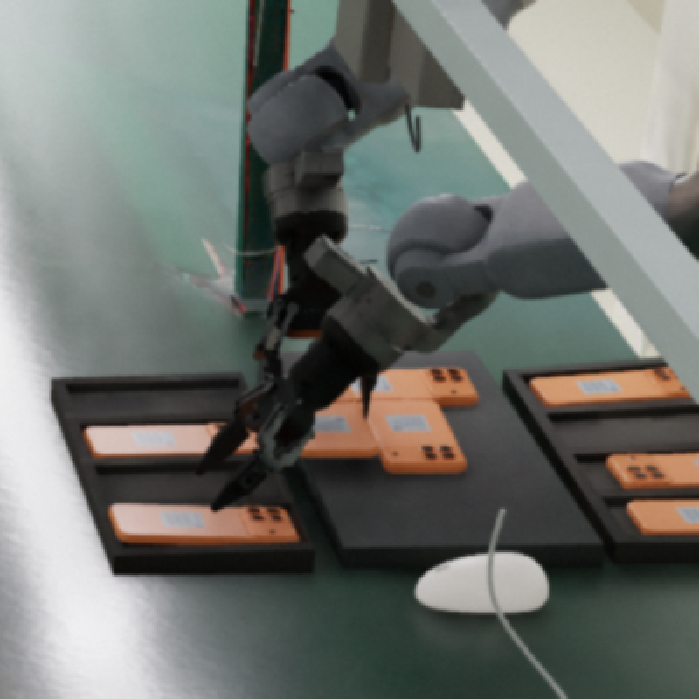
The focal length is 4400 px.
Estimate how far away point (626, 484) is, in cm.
407.8
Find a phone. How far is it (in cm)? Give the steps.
Position in the image: (138, 528)
Opposite edges: (111, 523), (293, 527)
Size in pixels = √((293 − 111)² + (527 − 523)²) = 182 px
Physical size ≈ 16.3 cm
Distance = focal length × physical size / size in pixels = 4400 × 16.3 / 182 = 394.1 cm
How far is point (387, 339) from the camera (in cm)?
386.5
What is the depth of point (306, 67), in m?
4.201
